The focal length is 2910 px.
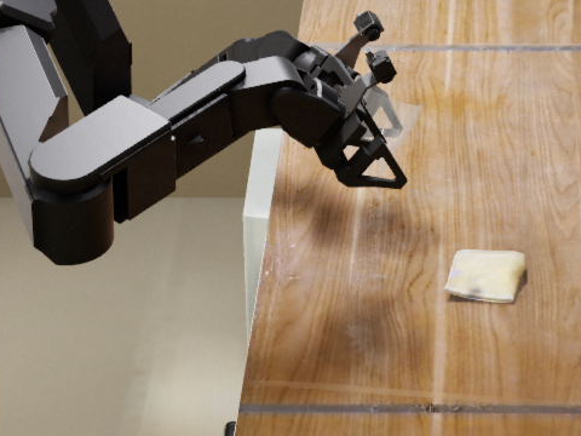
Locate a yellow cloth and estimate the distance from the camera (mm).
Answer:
[501, 268], 3463 mm

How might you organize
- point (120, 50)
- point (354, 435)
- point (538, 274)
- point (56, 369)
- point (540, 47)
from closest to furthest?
1. point (354, 435)
2. point (538, 274)
3. point (120, 50)
4. point (540, 47)
5. point (56, 369)

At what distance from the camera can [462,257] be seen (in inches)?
136.87

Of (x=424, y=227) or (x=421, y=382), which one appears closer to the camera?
(x=421, y=382)

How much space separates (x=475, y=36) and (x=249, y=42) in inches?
22.80

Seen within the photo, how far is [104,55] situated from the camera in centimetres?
380.8

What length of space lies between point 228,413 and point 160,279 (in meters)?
0.529

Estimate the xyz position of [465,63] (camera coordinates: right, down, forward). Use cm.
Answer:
(24.4, -21.6, 407.0)

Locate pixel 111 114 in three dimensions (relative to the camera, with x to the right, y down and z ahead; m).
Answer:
(-0.194, -0.113, 3.170)

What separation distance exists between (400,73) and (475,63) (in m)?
0.110

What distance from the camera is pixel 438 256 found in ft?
11.587

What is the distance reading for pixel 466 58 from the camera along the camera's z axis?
4086 mm

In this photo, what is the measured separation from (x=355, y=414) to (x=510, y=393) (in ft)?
0.581

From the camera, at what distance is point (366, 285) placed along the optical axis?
3.467m

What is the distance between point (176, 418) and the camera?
4.948 meters

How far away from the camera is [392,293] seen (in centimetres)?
344.5

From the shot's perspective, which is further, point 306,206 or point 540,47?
point 540,47

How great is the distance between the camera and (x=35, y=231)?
311.0 cm
